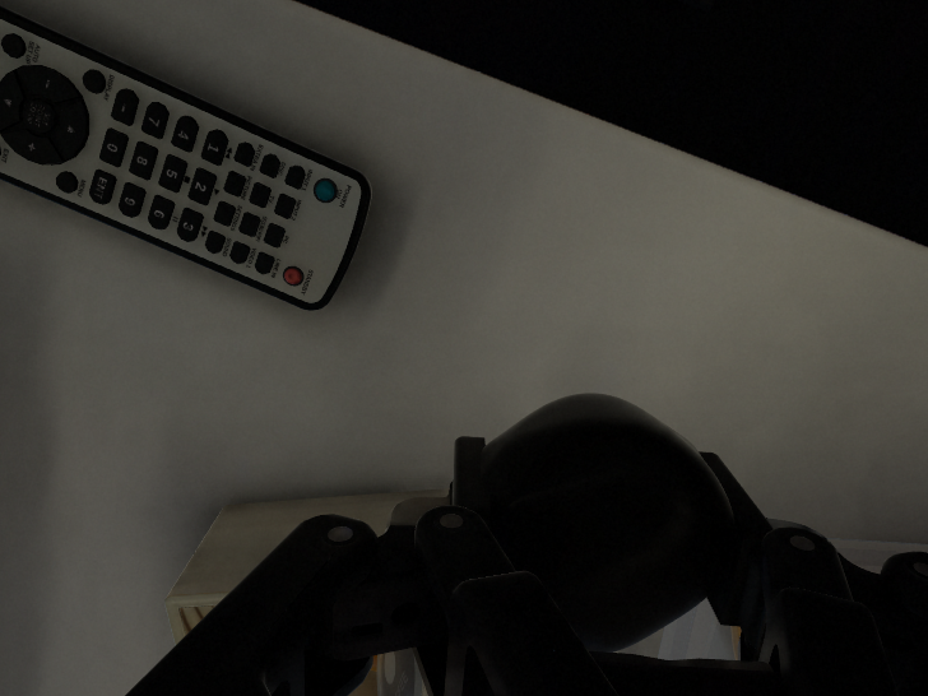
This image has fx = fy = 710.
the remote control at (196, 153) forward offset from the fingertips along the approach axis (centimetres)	8.7
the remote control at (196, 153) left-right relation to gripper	left
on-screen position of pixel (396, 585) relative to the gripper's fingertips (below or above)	below
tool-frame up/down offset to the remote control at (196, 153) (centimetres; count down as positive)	-7.1
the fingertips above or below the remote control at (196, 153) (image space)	below
